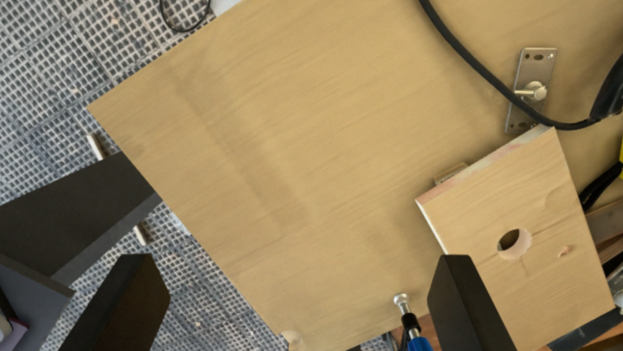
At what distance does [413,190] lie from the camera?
0.337 metres

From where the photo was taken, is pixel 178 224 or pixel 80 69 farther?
pixel 178 224

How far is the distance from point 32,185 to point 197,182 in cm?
135.0

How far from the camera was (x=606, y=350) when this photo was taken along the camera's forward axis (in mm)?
1316

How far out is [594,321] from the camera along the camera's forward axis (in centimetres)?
40.1

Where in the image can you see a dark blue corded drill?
(617, 91)

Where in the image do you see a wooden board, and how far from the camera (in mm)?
[544, 270], 338 mm

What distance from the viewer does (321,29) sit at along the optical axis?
28.5 cm

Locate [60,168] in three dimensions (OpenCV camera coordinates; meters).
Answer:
(-0.971, -0.026, 1.228)

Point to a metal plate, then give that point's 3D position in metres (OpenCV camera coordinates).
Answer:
(525, 82), at (0.208, -0.090, 0.297)

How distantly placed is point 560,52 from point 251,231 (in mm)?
361

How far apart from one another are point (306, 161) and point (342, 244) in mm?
110

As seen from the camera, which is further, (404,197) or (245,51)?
(404,197)

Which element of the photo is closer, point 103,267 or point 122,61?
point 122,61

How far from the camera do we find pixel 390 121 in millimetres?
312

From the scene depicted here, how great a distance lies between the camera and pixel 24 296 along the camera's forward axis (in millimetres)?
382

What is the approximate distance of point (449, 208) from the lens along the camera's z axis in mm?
304

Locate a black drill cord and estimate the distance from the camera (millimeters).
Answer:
[509,96], 283 millimeters

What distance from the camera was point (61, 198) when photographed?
21.94 inches

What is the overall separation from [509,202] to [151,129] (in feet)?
1.206

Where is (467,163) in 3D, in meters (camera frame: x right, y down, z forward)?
(0.167, -0.013, 0.327)
